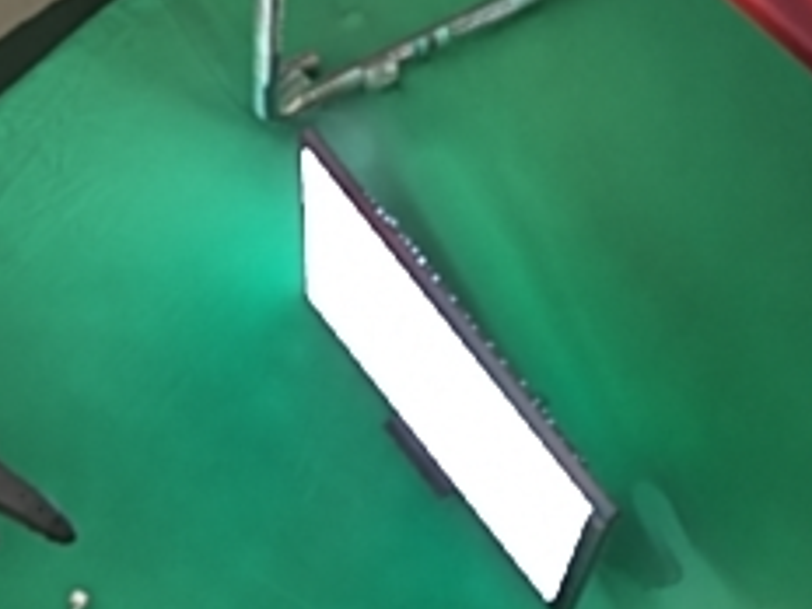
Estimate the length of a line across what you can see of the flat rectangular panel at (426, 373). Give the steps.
True size ≈ 24.9 cm
Edge pixels: (301, 218), (591, 578)
Apparent size = sqrt((591 - 301)^2 + (578 - 218)^2) = 462 px
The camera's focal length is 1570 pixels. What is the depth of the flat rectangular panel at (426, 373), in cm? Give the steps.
Distance = focal length * true size / apparent size = 1570 * 24.9 / 462 = 84.6 cm
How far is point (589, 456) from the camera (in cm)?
91.0
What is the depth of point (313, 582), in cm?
85.1
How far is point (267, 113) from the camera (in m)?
0.966
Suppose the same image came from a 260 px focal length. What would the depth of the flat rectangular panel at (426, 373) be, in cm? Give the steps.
Distance = focal length * true size / apparent size = 260 * 24.9 / 462 = 14.0 cm
